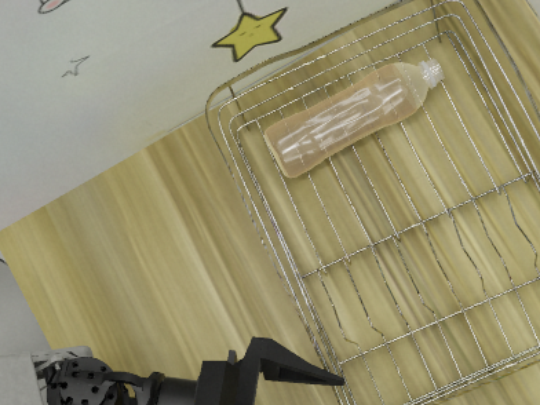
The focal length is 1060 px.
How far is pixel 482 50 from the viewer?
4.054 feet

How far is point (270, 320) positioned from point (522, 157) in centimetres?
33.1

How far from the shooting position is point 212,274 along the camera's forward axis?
119.7cm

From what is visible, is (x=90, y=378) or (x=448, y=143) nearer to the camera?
(x=90, y=378)

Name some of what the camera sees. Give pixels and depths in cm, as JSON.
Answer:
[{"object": "orange drink bottle", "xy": [367, 113], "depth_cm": 113.9}]

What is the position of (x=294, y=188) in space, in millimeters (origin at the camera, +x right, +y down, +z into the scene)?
(28, -17, 1215)

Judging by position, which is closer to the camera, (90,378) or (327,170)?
(90,378)

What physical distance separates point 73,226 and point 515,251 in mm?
505

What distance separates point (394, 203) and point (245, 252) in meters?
0.178

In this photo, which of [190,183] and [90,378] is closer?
[90,378]

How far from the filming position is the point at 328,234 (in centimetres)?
119.5

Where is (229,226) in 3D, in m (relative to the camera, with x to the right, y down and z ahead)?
(-0.046, 0.028, 1.211)

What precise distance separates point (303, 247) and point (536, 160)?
28.1cm

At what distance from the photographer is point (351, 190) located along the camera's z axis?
1206 mm

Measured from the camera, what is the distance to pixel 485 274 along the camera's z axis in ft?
3.810

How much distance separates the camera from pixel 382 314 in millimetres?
1162

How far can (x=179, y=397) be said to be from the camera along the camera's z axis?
0.901 meters

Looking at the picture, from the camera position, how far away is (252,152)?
123.3 centimetres
